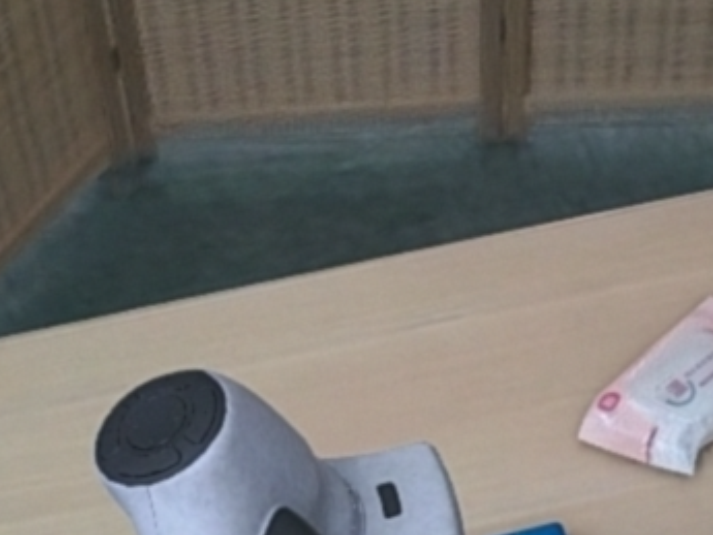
The pink wet wipes pack at <656, 410> sits 1.6 metres from the camera.
Looking through the camera, the spot at pixel <453, 48> is about 2.6 metres away.
Of the spot at pixel <528, 343> and the spot at pixel <647, 83>, the more remote from the camera is the spot at pixel <647, 83>.
